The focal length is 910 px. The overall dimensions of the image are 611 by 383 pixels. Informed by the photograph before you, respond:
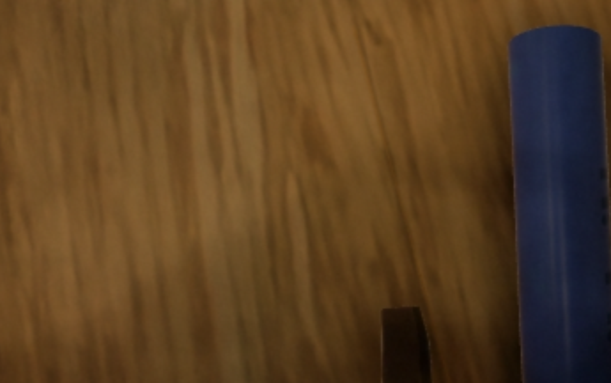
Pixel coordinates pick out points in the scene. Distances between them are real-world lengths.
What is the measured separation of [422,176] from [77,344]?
0.08 metres

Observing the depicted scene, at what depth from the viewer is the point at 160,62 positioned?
196mm

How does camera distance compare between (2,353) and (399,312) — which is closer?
(399,312)

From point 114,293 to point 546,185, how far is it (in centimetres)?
8.8

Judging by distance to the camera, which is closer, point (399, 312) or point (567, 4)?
point (399, 312)

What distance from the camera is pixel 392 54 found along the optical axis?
0.19 m

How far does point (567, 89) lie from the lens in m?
0.17

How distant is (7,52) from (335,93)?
70mm

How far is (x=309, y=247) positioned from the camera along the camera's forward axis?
186mm

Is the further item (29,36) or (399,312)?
(29,36)

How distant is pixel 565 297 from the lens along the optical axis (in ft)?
0.53

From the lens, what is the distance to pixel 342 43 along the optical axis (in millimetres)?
194

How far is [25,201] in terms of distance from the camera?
0.630ft

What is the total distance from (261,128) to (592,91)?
2.65 inches

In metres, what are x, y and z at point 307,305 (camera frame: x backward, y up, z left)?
(-0.184, -0.023, 0.000)

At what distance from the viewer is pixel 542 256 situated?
0.545 ft

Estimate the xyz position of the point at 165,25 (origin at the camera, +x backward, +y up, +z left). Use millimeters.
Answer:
(-198, 35, 30)

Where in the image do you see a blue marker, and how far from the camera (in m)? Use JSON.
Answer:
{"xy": [542, 188], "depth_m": 0.168}
